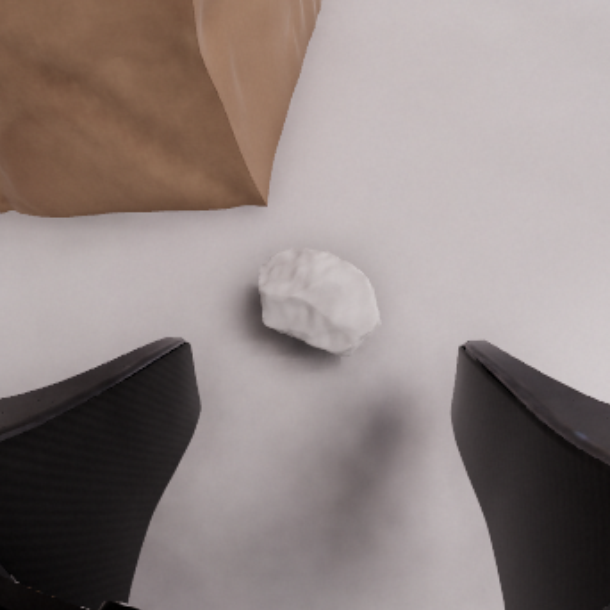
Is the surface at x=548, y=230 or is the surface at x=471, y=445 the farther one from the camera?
the surface at x=548, y=230
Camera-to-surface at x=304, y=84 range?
167 mm
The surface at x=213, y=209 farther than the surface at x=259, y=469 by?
34 mm
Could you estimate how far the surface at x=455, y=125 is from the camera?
148 mm
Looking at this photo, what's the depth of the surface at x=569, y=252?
122 mm
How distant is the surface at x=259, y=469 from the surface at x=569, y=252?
125 mm
